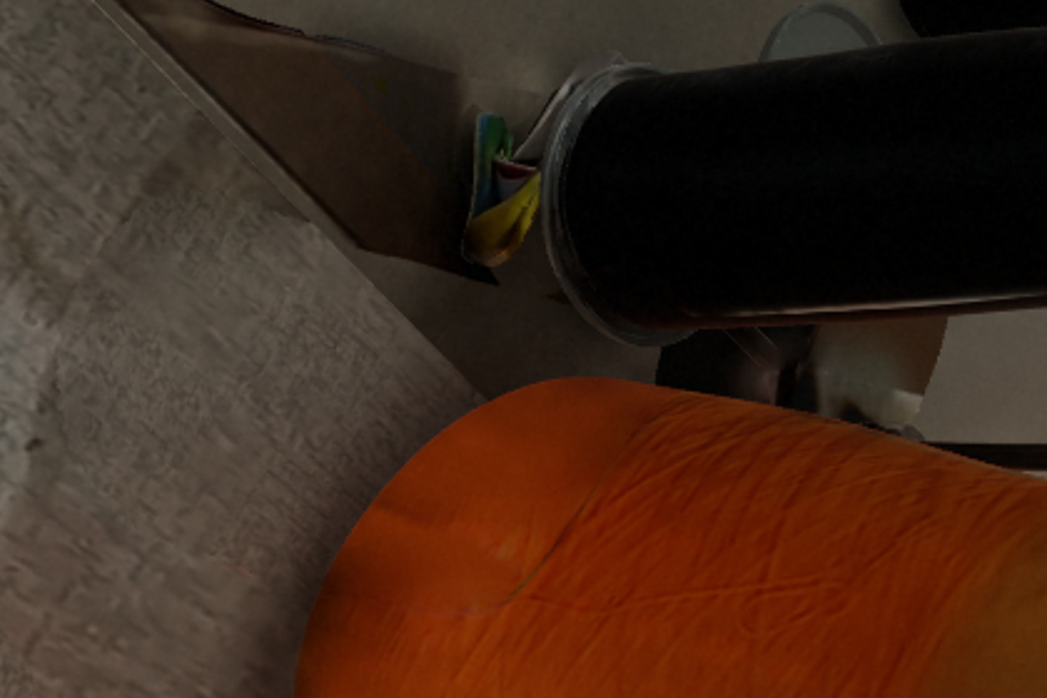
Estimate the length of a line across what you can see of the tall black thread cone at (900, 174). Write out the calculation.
Actual span ~ 6.5 cm
Endpoints: (890, 42), (912, 319)
Apparent span = sqrt((912 - 890)**2 + (319 - 42)**2) = 278 px
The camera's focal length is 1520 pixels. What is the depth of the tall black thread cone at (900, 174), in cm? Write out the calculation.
Depth = focal length * actual span / apparent span = 1520 * 6.5 / 278 = 35.5 cm
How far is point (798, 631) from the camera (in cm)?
27.2
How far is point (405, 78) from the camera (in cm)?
42.6
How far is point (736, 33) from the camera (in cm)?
52.6
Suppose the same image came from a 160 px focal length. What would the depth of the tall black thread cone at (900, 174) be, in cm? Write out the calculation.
Depth = focal length * actual span / apparent span = 160 * 6.5 / 278 = 3.7 cm
